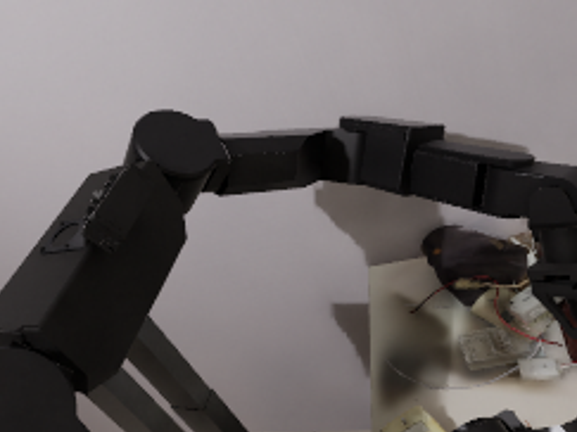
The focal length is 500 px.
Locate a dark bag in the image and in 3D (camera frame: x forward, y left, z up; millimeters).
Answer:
(471,255), at (1069, -337, -81)

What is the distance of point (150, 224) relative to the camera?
58.0cm

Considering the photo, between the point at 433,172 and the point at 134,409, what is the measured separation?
0.550 metres

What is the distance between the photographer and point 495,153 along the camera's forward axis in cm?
73.9

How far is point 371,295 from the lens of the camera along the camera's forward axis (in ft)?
3.748

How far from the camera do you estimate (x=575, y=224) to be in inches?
26.18

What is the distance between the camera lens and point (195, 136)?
68.4 cm

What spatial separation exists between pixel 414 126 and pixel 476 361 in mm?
430

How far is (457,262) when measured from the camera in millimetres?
1068

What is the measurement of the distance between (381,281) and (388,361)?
0.214 meters

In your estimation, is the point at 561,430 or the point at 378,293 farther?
the point at 378,293

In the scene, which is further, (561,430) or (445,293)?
(445,293)

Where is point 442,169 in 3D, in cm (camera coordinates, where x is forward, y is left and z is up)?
(77.1, -20.3, 6.1)

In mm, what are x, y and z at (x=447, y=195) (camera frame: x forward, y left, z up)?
(774, -211, 25)

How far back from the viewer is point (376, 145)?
837 mm

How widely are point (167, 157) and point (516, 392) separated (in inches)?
26.55

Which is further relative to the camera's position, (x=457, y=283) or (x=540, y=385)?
(x=457, y=283)

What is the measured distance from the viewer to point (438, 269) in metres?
1.073
